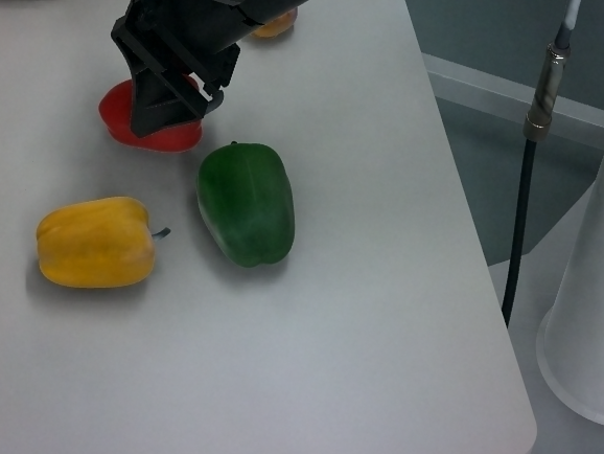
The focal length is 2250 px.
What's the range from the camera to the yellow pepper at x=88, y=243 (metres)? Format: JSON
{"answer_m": 1.72}
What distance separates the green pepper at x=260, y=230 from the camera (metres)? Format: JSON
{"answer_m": 1.75}
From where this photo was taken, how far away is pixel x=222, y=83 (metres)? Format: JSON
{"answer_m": 1.76}
